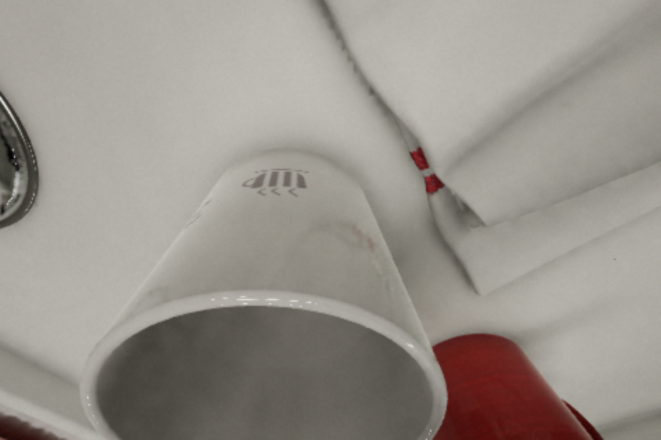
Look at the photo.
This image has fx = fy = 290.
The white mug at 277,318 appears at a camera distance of 14.3 cm.
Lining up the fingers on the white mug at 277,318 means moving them 1.5 cm left and 4.4 cm up.
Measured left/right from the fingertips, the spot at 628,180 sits 14.7 cm right.
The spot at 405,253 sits 9.5 cm from the gripper's fingertips.
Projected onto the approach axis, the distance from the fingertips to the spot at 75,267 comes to 3.4 cm.
